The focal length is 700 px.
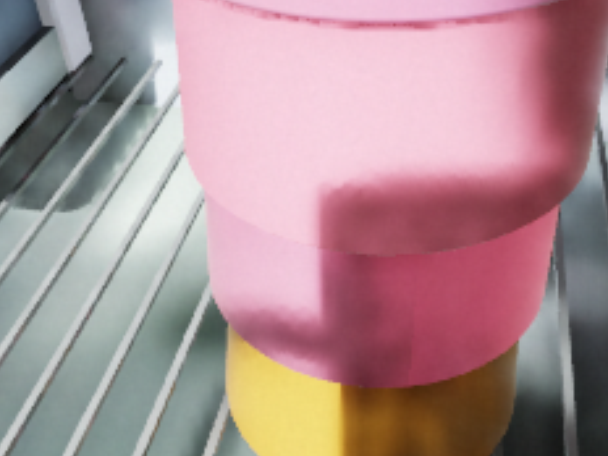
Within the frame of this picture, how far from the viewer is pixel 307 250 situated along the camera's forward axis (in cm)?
11.9

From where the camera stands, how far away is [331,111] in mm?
99

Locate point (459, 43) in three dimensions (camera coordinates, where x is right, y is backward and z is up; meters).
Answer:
(0.020, -0.092, 0.023)

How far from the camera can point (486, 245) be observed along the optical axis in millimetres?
118

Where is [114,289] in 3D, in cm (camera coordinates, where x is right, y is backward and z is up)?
(-7.1, -25.9, -2.4)

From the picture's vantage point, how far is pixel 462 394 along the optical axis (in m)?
0.15

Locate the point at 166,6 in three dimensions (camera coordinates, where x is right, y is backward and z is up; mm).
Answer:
(-63, -326, 99)

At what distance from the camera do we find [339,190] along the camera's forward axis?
106mm

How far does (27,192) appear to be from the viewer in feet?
1.01

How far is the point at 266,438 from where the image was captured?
164 millimetres

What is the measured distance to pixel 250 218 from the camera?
0.386 feet

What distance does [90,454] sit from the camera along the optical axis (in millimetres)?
205
